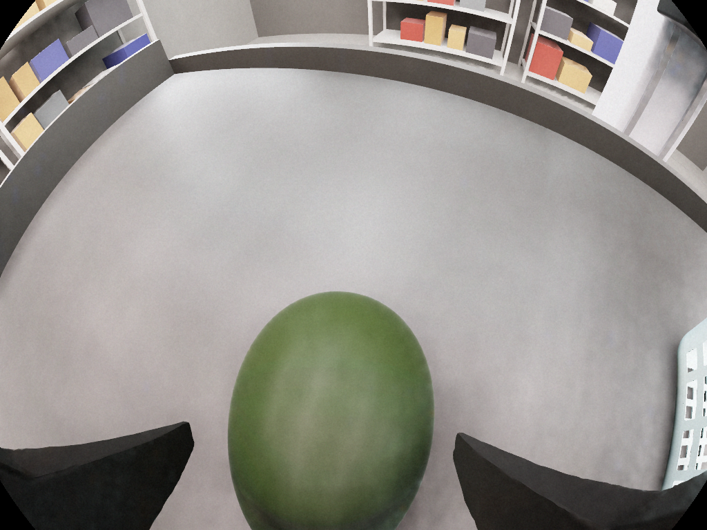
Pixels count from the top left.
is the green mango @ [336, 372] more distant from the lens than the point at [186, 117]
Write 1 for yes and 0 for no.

0

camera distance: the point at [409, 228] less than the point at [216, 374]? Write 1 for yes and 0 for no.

0

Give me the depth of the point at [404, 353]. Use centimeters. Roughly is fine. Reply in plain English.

The camera's distance to the point at [404, 353] comes out to 7 cm.

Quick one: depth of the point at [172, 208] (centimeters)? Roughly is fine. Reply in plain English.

As far as I can tell, the point at [172, 208] is 18 cm from the camera.

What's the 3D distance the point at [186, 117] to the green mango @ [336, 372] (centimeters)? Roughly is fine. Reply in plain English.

Taking depth into account, the point at [186, 117] and the green mango @ [336, 372] are 32 cm apart.

